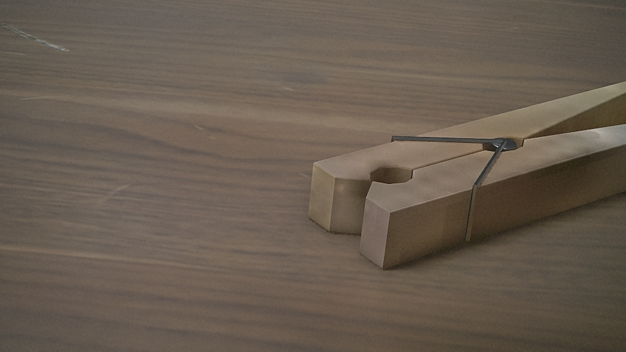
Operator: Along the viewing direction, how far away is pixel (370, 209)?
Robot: 34.3 cm.
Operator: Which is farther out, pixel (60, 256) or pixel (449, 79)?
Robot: Pixel (449, 79).
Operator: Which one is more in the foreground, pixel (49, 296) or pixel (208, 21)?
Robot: Pixel (49, 296).
